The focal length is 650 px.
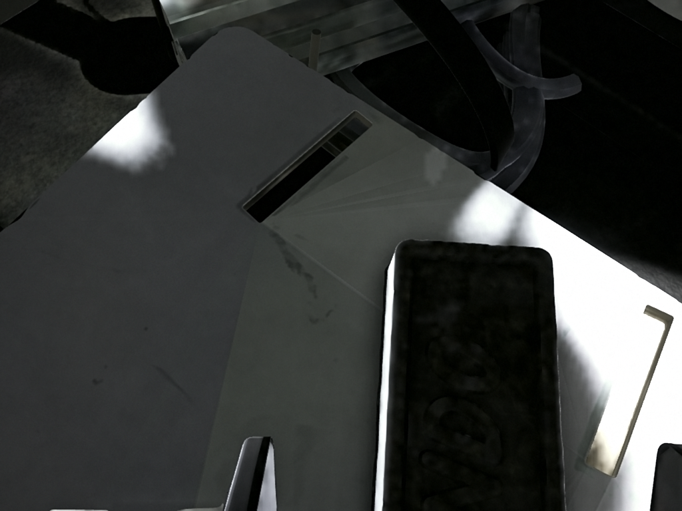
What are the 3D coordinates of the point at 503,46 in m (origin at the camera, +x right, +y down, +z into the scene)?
(0.087, -0.112, 0.351)

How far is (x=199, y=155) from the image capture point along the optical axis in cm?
25.3

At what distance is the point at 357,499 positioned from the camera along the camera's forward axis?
0.203 m

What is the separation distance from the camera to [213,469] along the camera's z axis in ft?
0.680

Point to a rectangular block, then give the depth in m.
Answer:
(478,383), 0.188 m

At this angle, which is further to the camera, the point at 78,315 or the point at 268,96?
the point at 268,96

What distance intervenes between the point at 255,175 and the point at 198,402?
0.087m

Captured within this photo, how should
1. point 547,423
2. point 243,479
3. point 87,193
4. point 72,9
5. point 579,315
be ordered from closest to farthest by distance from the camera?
1. point 243,479
2. point 547,423
3. point 579,315
4. point 87,193
5. point 72,9

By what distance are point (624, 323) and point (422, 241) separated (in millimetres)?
79

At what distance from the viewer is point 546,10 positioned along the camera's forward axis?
35.4 centimetres

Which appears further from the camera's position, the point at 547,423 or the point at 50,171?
the point at 50,171

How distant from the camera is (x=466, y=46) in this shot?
0.877 feet

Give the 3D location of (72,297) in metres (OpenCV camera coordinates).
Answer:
(-0.095, 0.015, 0.231)

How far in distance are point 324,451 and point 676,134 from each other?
9.27 inches

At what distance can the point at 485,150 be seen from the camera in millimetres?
310

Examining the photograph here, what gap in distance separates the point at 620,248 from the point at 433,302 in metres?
0.165

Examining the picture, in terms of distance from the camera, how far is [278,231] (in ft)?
0.785

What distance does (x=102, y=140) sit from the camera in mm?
256
